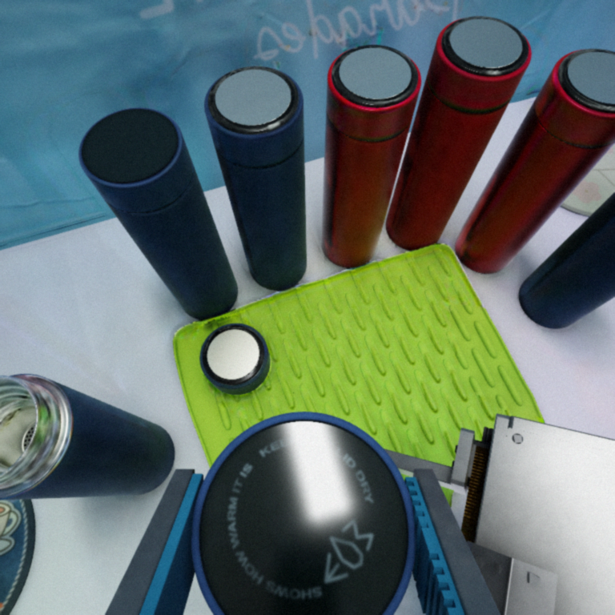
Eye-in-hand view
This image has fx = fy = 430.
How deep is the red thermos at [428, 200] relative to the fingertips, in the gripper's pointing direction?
Around 29.5 cm to go.
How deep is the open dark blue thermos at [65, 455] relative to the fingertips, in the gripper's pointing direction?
Close to 7.7 cm.
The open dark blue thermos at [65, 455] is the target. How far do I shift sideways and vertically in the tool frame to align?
Go 12.4 cm to the left and 3.9 cm down.
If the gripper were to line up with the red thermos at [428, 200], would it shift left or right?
Confirmed: right.
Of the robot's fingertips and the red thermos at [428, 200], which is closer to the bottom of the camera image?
The robot's fingertips are closer to the bottom edge than the red thermos at [428, 200].
